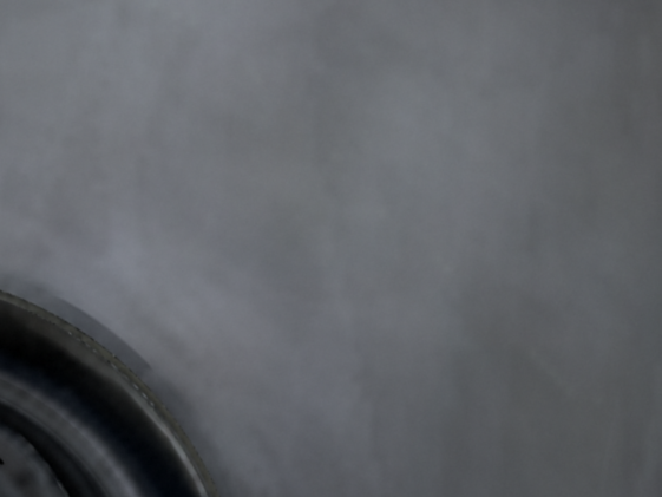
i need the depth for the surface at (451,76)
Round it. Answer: about 0.23 metres
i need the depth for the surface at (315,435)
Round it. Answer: about 0.22 metres
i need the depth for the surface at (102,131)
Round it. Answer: about 0.22 metres
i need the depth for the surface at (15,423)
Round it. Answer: about 0.24 metres
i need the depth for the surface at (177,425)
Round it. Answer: about 0.22 metres
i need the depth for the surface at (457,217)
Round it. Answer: about 0.23 metres
